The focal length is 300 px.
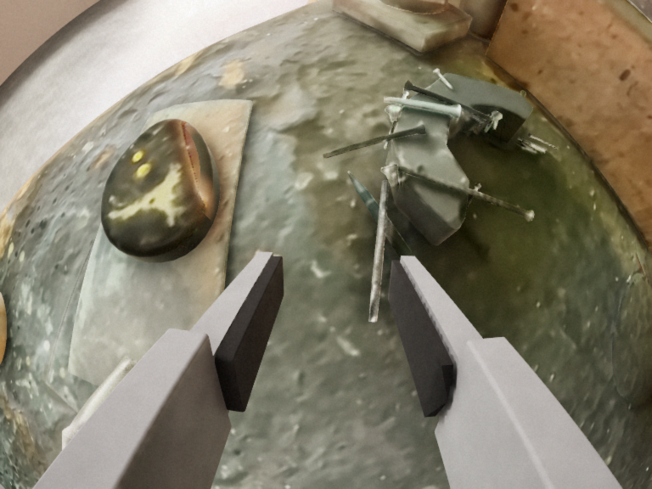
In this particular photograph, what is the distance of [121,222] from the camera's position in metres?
0.122

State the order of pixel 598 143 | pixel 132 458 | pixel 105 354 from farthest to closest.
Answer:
1. pixel 598 143
2. pixel 105 354
3. pixel 132 458

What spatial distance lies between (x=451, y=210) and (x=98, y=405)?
0.549 ft

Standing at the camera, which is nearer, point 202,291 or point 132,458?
point 132,458

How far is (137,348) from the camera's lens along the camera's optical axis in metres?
0.118

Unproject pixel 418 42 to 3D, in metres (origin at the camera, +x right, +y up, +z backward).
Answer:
(0.067, 0.145, -0.173)

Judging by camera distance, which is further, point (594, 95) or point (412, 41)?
point (412, 41)

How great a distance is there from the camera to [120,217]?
0.123 meters

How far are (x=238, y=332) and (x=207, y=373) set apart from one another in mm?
10

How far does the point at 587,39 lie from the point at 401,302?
0.665 ft

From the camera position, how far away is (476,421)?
0.098 feet

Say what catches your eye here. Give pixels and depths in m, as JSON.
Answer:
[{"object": "dark rounded disc", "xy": [151, 194], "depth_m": 0.125}, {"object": "screw", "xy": [452, 110], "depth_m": 0.123}]

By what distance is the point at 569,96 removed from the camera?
0.139 meters

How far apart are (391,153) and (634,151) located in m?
0.174

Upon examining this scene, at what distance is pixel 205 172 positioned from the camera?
127mm

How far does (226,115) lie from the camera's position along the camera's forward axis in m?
0.158

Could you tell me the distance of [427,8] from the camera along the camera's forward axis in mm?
165

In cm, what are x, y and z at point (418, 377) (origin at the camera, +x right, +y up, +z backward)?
(1.7, -2.4, -4.9)
